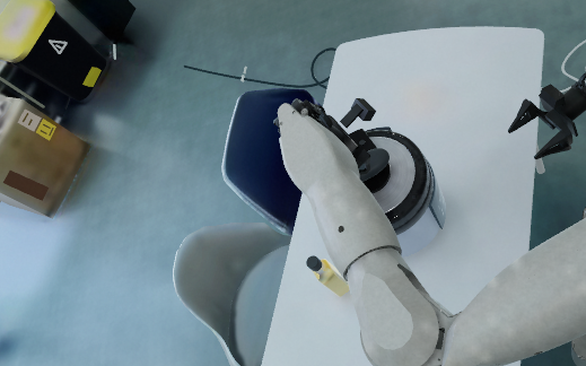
The surface at column 350, row 271 or the surface at column 262, row 252, which one's closer?
=> The surface at column 350, row 271
What's the range from the camera to the surface at column 419, row 364, in cm?
=> Roughly 70.9 cm
Tell me if the surface at column 366, row 311 is beyond 40 cm from the camera.
=> Yes
I'd like the distance from the camera to the surface at column 393, row 350. Use cm.
=> Roughly 71.1 cm
How far into the scene is the surface at column 368, row 329, counting from the camera, in cm?
=> Roughly 74.3 cm
What depth would a depth sensor at the camera report for the surface at column 377, row 237, in cm?
=> Roughly 80.9 cm
Estimate the real-world distance between the surface at column 377, row 237 and the surface at column 368, row 329. Use cm.
=> Roughly 13.3 cm
